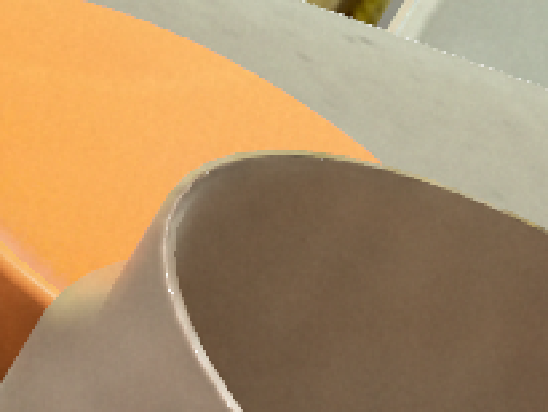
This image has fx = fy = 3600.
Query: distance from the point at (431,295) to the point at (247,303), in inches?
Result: around 0.8 inches
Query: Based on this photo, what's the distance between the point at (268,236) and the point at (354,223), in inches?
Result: around 0.4 inches
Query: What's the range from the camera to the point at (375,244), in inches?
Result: around 13.8 inches
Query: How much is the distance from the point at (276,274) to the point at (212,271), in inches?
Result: around 0.4 inches
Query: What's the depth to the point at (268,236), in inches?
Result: around 13.5 inches
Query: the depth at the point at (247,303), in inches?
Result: around 13.7 inches
